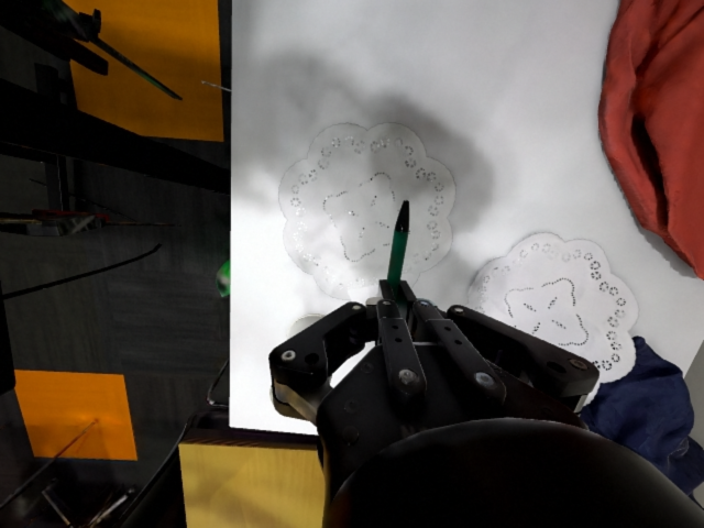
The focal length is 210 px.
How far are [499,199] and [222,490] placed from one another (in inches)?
26.90

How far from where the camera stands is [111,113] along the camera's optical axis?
2.969ft

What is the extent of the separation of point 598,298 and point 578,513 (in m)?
0.44

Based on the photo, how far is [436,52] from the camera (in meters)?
0.26

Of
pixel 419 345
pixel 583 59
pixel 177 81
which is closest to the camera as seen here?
pixel 419 345

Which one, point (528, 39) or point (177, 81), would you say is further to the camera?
point (177, 81)

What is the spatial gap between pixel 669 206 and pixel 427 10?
1.233 ft

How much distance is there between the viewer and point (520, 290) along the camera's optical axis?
1.053ft

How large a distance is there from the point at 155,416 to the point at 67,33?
1716mm

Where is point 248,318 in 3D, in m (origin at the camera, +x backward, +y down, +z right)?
(-0.328, 0.084, -0.161)

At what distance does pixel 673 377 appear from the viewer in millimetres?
297

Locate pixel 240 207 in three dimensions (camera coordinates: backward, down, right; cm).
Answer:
(-29.4, -7.9, -15.5)

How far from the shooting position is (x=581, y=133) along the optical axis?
279mm

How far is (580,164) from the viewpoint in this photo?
0.29m

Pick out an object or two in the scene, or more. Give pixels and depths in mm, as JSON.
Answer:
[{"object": "white paper doily", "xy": [340, 178], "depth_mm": 286}, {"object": "green pen", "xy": [402, 231], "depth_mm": 136}]

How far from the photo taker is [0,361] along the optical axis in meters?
0.22

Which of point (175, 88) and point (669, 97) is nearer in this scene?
point (669, 97)

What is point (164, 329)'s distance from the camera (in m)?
1.11
